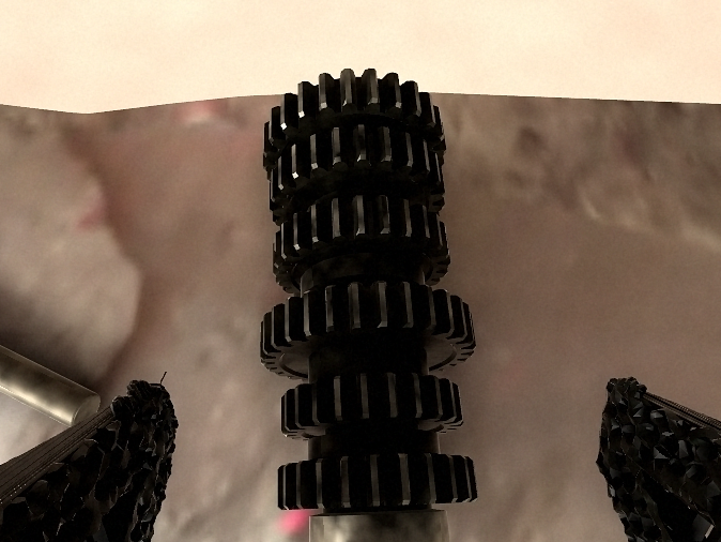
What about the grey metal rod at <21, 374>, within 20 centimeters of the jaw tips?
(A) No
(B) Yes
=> B
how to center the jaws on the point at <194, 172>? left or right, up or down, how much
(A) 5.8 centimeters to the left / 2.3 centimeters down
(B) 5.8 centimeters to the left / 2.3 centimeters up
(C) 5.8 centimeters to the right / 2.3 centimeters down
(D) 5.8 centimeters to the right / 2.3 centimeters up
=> B
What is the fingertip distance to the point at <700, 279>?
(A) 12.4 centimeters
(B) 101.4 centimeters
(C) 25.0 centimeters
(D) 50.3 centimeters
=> A
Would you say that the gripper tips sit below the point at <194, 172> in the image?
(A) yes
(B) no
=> A
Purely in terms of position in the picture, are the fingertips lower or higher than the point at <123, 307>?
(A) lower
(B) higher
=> A
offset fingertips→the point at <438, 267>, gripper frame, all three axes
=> 1.6 centimeters to the right / 1.4 centimeters up / 3.7 centimeters forward
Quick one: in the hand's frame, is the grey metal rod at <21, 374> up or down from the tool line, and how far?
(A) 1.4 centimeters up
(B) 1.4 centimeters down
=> B
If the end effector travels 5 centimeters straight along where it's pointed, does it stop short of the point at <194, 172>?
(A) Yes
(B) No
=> A
